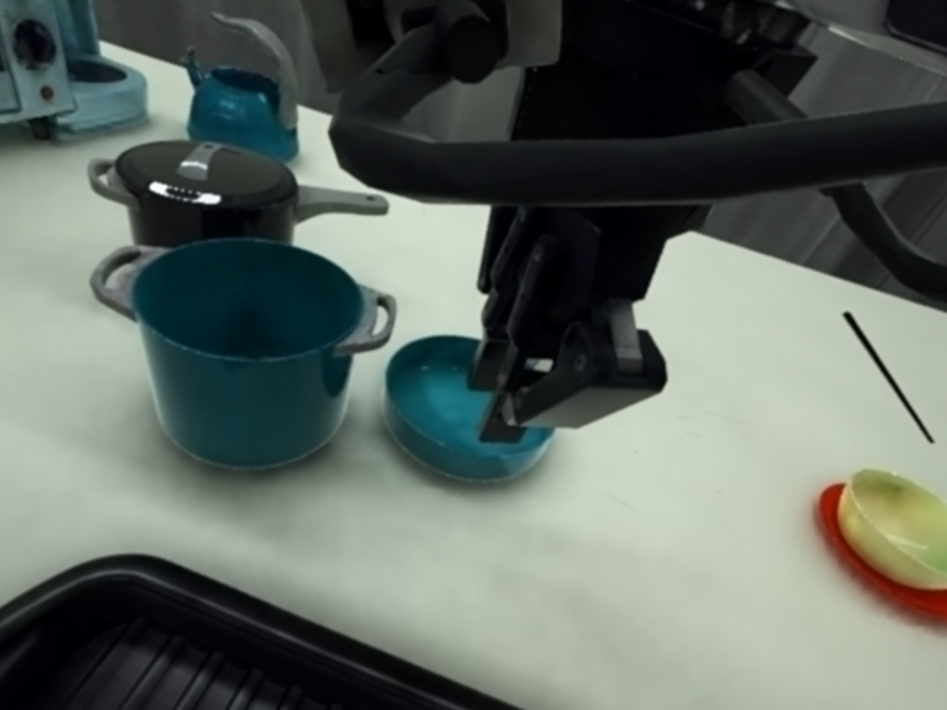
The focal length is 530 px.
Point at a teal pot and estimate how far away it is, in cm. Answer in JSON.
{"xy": [270, 361], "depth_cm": 23.8}
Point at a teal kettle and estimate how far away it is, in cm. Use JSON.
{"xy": [211, 116], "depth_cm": 56.3}
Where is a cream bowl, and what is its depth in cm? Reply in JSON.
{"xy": [924, 554], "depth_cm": 34.2}
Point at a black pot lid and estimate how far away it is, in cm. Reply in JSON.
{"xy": [164, 178], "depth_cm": 33.1}
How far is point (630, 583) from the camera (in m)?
0.289
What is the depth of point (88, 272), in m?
0.390
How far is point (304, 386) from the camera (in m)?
0.259
